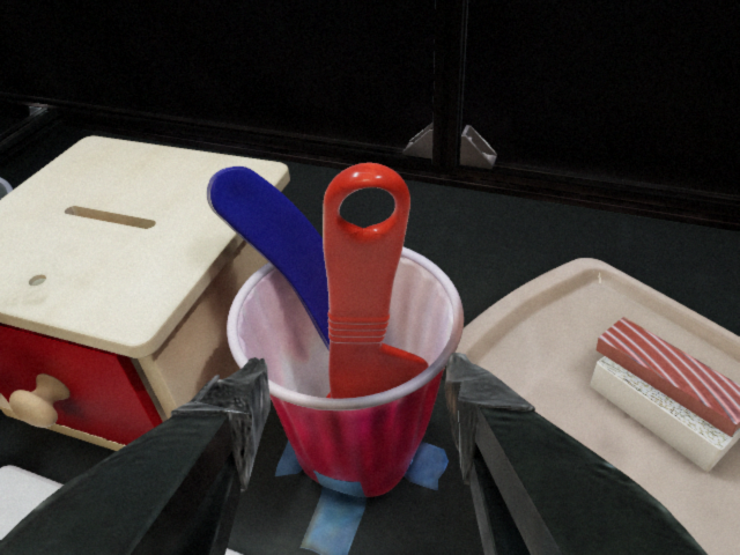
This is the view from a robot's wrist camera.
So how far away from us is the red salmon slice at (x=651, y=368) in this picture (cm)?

Approximately 31.4 cm

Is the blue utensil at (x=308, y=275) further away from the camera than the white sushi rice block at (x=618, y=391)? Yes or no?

No

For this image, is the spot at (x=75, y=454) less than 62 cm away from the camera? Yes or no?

Yes

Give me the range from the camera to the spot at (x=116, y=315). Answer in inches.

Approximately 10.3 in

